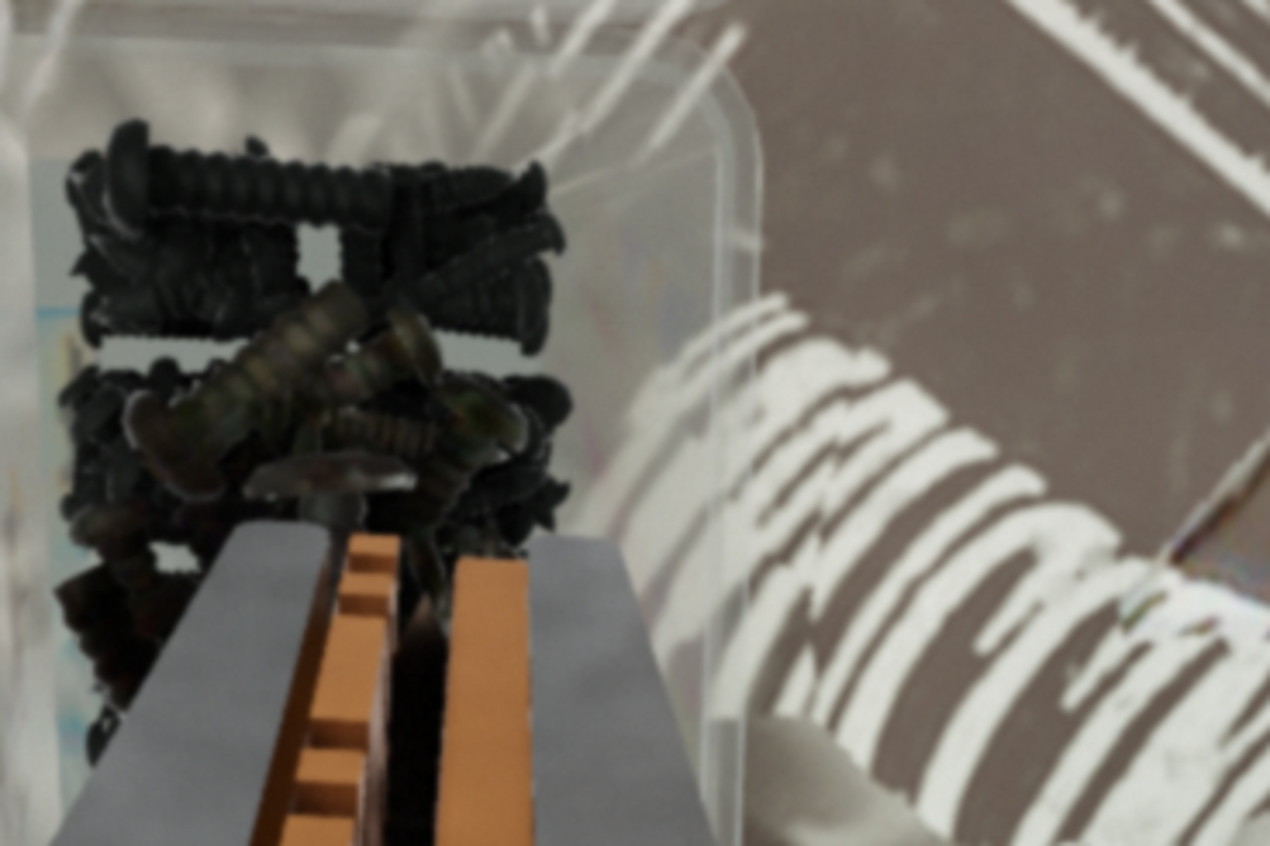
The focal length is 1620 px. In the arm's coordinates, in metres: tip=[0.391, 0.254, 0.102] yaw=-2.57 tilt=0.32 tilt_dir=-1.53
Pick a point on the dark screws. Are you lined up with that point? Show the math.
Dark screws: pixel (436, 243)
Going straight down, the gripper lands at: (358, 581)
Offset right in the picture ≈ 0.005 m
Offset up in the picture ≈ 0.022 m
Picture right, in the arm's axes = (cos(yaw), sin(yaw)) = (cos(-2.57), sin(-2.57)) = (-0.841, -0.541)
Picture up, in the arm's axes = (-sin(yaw), cos(yaw)) = (0.541, -0.841)
Move = offset right · picture right + offset up · picture up = 0.005 · (-0.841, -0.541) + 0.022 · (0.541, -0.841) = (0.008, -0.021) m
New position = tip + move = (0.391, 0.254) + (0.008, -0.021) = (0.399, 0.233) m
Length of the move = √(0.008² + (-0.021)²) = 0.022 m
Lined up (within 0.02 m)? 0.022 ≥ 0.02, so no
